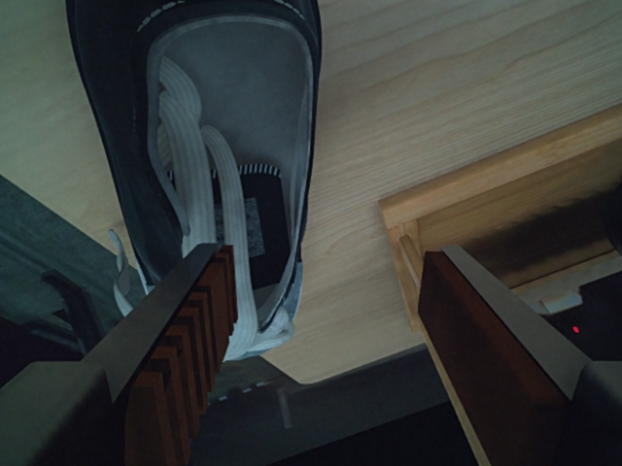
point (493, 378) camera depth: 0.04 m.
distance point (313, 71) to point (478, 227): 0.23 m.
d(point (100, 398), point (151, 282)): 0.16 m.
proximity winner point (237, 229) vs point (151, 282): Point (237, 229).
